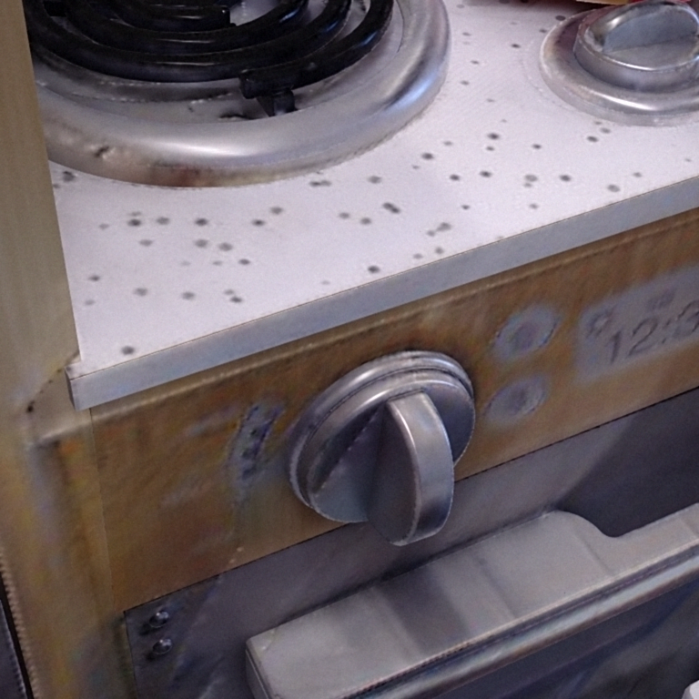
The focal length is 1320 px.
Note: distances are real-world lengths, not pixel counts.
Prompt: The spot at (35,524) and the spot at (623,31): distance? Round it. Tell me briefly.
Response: Estimated: 20 cm.

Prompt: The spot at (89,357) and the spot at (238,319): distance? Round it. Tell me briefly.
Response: Estimated: 3 cm.

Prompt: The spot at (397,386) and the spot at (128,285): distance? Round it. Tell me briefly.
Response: Estimated: 7 cm.

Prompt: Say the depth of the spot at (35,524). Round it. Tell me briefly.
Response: About 31 cm from the camera.

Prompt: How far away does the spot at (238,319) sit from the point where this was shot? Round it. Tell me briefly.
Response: Maybe 29 cm.

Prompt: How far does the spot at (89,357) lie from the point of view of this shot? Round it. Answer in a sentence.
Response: The camera is 28 cm from the spot at (89,357).

